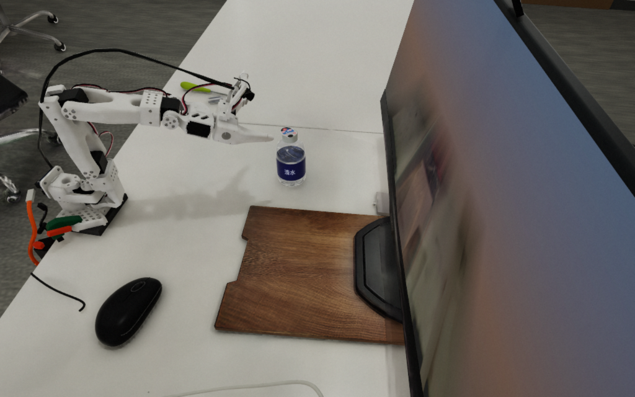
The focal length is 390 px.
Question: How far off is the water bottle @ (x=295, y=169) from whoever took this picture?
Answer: ~77.7 cm

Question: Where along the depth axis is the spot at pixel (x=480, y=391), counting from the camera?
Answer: ~30.4 cm

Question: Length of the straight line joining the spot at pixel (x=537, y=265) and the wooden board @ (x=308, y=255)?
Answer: ~45.5 cm

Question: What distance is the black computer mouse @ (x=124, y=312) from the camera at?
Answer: ~58.0 cm

